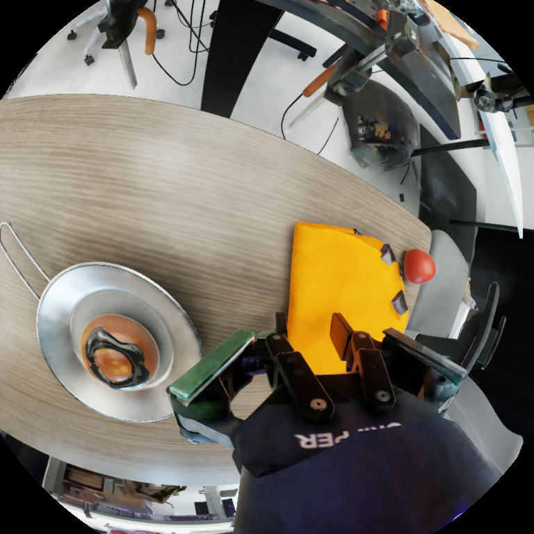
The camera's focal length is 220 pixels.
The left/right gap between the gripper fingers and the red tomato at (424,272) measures 13.5 centimetres right.
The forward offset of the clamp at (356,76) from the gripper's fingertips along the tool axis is 1.9 centimetres.
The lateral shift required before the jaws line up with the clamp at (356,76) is 5.3 centimetres right.
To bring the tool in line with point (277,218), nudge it left.
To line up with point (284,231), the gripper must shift left.
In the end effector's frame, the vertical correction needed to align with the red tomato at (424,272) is 3.4 centimetres up.
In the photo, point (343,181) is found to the right of the gripper.
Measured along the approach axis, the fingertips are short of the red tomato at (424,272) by 3.4 centimetres.
